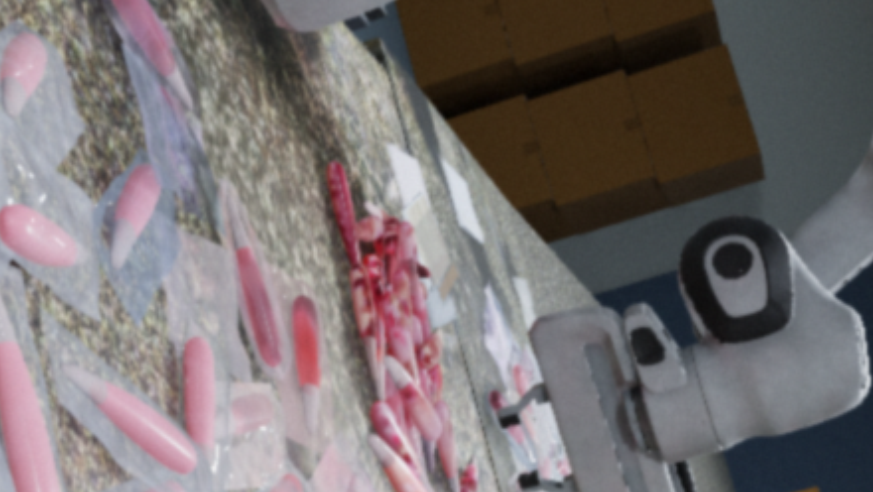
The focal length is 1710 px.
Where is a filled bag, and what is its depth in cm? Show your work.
Position in the image: (276, 354)
Edges: (223, 178), (280, 382)
Span in pixels = √((280 - 223)² + (382 - 178)²) = 212 px
Physical span ≈ 11.6 cm
Depth = focal length × physical span / span in pixels = 1710 × 11.6 / 212 = 93.6 cm
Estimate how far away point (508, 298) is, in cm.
203.1
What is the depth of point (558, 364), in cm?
139.2
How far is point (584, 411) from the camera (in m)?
1.39
